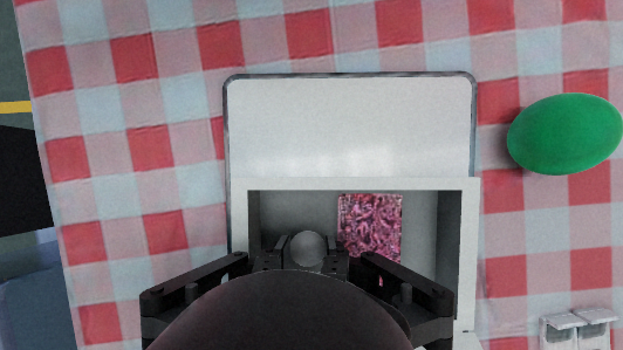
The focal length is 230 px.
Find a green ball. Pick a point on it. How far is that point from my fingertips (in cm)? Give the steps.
Where the fingertips would meet: at (307, 250), depth: about 18.6 cm
Green ball: at (552, 122), depth: about 16.3 cm
Forward = object depth - fingertip depth = 16.3 - 18.6 = -2.3 cm
Right of the fingertips: about 17.4 cm
Down from the fingertips: about -9.6 cm
Straight-line distance = sqrt(forward^2 + right^2 + down^2) = sqrt((-2.3)^2 + 17.4^2 + (-9.6)^2) = 20.0 cm
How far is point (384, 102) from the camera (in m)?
0.209
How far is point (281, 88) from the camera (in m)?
0.209
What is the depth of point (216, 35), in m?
0.211
